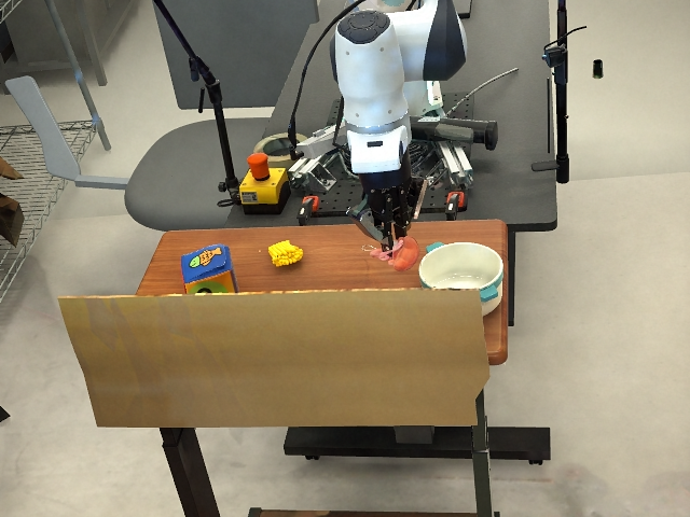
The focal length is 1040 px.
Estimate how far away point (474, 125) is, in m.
1.935
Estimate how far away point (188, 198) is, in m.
2.471
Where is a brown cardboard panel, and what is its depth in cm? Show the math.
Pixel: (187, 335)
Edges: (77, 360), (487, 356)
Span in pixels = sqrt((487 - 77)^2 + (360 - 356)^2) = 410 px
Real span: about 59.5 cm
Depth = focal length * real span / span in pixels = 1040 * 59.5 / 410 = 150.9 cm
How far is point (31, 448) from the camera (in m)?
2.530
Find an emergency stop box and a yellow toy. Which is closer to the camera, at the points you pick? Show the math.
Emergency stop box: pixel (260, 183), depth: about 191.0 cm
Yellow toy: pixel (286, 249), depth: about 170.3 cm
Depths: 170.3 < 191.0
Answer: yellow toy
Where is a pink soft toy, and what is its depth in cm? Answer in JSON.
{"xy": [403, 259], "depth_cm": 149.9}
